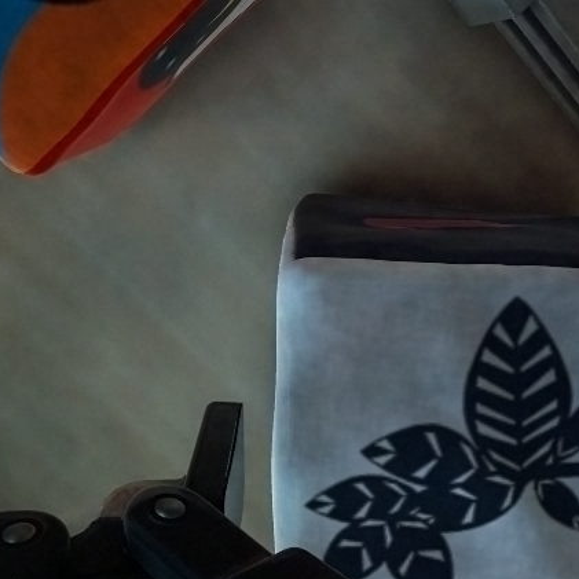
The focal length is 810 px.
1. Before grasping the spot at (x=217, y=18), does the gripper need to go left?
Yes
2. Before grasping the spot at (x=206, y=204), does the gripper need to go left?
Yes
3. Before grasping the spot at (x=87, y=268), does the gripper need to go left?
Yes
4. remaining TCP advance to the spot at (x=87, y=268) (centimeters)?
6.7 centimeters
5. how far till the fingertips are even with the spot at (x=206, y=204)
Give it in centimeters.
6.7 centimeters
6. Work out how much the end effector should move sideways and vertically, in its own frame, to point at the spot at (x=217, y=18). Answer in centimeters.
4.9 centimeters to the left; 8.1 centimeters up
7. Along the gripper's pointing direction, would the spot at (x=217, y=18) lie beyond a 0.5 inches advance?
Yes
